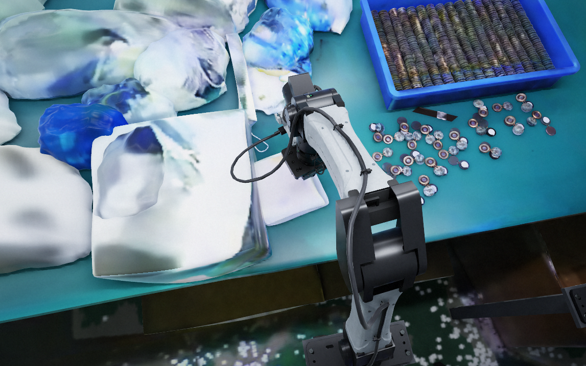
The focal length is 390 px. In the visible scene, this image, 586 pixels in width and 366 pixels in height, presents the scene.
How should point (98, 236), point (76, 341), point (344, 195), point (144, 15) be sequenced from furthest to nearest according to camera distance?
point (76, 341) > point (144, 15) > point (98, 236) > point (344, 195)

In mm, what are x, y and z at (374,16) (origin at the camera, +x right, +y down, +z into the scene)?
(208, -429, 1000)

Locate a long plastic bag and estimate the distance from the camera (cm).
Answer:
(99,39), 87.0 cm

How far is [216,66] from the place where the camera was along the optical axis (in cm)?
91.9

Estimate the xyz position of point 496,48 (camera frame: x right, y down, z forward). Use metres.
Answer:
(0.511, -0.337, 0.981)

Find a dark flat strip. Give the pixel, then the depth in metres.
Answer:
(450, 118), 0.960 metres

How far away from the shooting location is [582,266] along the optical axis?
1.520m

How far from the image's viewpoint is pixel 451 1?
1057 mm

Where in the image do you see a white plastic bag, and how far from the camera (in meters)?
[200,226], 0.768 meters

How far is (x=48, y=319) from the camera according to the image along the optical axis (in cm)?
152.9

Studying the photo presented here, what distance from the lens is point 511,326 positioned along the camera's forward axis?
1.456 meters

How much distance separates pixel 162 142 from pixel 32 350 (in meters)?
1.231

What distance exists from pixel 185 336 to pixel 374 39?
4.181 feet

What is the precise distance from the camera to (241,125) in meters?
0.850

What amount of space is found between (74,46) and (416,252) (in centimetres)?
84.6

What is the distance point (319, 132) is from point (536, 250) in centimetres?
103.4

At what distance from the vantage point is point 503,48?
987mm

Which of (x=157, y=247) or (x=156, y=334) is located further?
(x=156, y=334)

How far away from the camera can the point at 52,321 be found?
5.009ft
